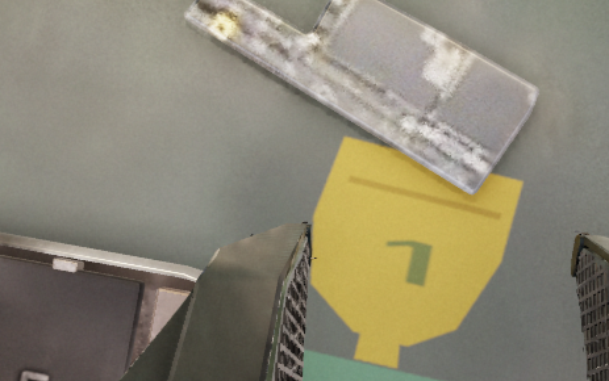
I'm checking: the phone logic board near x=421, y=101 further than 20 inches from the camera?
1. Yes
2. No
2
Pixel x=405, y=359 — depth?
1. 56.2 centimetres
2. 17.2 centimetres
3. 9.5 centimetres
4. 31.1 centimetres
2
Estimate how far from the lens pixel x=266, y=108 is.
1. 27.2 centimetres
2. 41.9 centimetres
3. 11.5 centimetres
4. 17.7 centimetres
4
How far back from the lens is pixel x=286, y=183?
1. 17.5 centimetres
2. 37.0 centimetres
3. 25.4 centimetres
1
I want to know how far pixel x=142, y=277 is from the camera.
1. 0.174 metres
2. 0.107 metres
1
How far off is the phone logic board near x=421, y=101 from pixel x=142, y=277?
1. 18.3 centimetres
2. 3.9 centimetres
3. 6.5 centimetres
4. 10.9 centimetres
3
